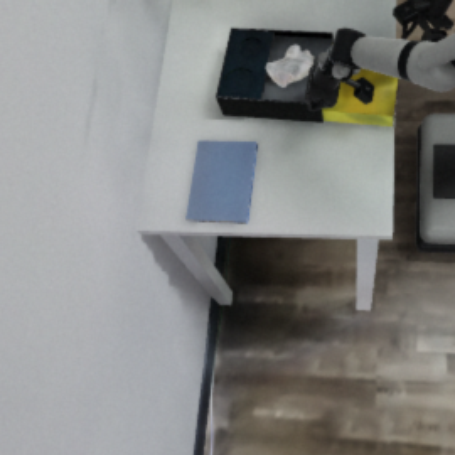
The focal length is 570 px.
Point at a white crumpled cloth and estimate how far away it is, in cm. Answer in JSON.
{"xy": [290, 64], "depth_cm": 133.3}
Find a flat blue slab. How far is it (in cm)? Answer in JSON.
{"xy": [213, 179], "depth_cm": 135.1}
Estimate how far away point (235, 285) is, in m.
2.074
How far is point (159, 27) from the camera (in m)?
1.453
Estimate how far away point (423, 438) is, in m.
1.841
